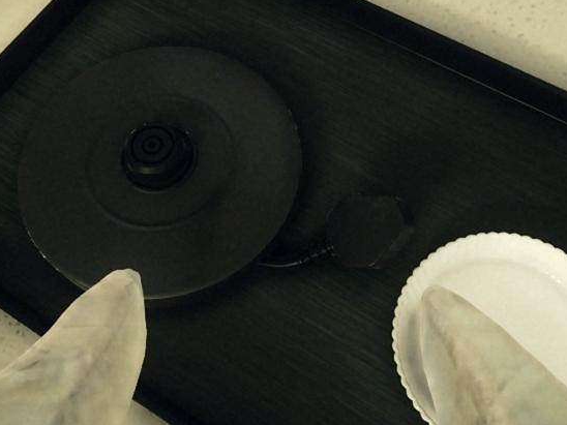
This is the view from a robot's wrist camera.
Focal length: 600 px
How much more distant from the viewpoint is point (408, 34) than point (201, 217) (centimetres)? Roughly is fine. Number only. 5
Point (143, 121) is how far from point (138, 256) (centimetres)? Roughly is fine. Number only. 7
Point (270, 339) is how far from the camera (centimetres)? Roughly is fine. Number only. 28
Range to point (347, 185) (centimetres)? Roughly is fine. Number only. 31
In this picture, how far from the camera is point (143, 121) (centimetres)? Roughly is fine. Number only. 30
